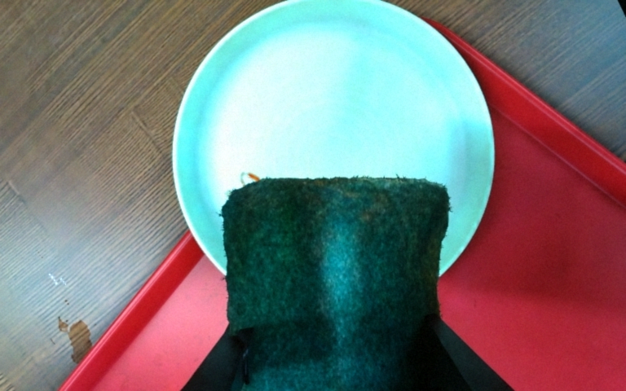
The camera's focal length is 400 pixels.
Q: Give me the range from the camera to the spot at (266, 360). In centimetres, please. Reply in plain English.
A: Depth: 9.3 cm.
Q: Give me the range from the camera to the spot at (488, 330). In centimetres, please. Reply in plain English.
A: Depth: 24.9 cm.
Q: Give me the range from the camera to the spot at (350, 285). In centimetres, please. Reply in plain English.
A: Depth: 9.8 cm.
